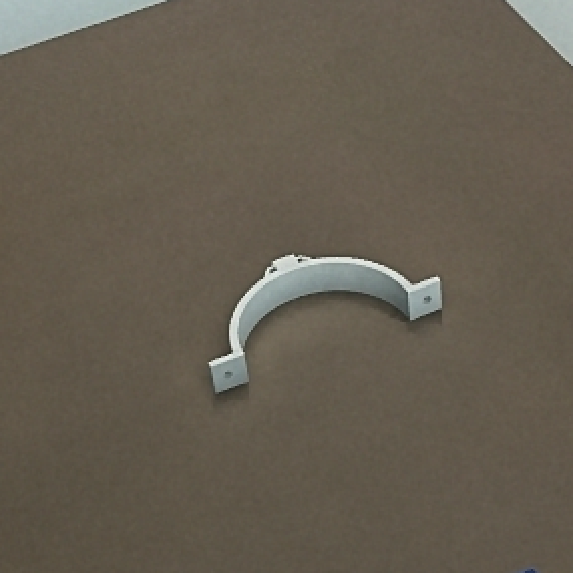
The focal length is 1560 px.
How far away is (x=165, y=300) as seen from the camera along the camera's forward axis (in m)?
1.021

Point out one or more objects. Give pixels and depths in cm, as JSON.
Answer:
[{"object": "white curved pipe clamp", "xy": [290, 282], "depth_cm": 99.9}]

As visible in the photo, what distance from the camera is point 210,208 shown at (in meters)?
1.083

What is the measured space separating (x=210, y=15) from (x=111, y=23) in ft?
0.265

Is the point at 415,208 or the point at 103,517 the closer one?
the point at 103,517

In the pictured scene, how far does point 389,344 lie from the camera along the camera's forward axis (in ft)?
3.189

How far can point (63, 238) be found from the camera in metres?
1.076

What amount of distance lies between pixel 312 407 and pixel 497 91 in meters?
0.323

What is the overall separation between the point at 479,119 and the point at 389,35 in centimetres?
12.7

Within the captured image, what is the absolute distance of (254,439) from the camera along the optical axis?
927mm

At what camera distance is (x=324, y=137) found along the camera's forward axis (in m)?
1.126

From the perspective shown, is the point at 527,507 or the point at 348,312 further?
the point at 348,312

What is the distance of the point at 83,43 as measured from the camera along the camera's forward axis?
1.246 meters

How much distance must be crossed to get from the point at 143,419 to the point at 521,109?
1.217ft

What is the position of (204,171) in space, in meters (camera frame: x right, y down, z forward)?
(-0.059, -0.082, 1.112)

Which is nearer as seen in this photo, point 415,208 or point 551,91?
point 415,208

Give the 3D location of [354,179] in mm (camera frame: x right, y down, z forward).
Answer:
(47, -74, 1088)

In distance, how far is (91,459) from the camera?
0.928m
